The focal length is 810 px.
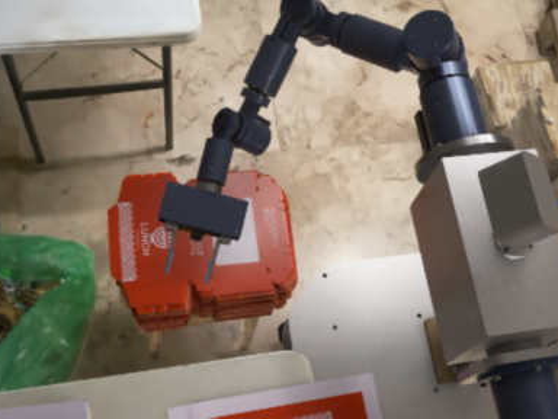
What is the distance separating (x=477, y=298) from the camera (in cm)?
119.1

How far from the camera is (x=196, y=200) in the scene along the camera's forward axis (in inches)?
61.08

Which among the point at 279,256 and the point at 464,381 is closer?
the point at 464,381

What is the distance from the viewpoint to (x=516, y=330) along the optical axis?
3.862 feet

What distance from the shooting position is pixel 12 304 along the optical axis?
2.240m

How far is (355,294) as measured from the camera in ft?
6.912

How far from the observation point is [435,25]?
140.4 cm

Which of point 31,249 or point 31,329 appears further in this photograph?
point 31,249

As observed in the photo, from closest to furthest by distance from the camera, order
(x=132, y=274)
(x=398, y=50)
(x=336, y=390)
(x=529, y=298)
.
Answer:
1. (x=529, y=298)
2. (x=398, y=50)
3. (x=336, y=390)
4. (x=132, y=274)

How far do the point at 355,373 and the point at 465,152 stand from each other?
87.1cm

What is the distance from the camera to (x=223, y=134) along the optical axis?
5.207 feet

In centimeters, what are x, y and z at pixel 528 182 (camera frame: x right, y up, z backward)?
(32.3, 3.5, -103.5)

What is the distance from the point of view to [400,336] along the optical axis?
6.812 feet

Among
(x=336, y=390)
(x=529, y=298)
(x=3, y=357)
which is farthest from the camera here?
(x=3, y=357)

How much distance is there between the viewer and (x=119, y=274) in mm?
1859

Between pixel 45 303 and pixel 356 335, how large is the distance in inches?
32.16

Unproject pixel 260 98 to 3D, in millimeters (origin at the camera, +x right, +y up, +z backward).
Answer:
(-36, 220, -1601)

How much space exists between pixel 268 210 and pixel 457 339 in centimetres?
76.7

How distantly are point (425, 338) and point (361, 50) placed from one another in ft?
2.783

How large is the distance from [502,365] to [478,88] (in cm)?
150.8

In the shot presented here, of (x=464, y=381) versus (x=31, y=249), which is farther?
(x=31, y=249)

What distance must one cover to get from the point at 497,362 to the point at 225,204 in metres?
0.617

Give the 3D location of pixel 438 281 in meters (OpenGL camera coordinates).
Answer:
(0.268, -0.121, -1.351)
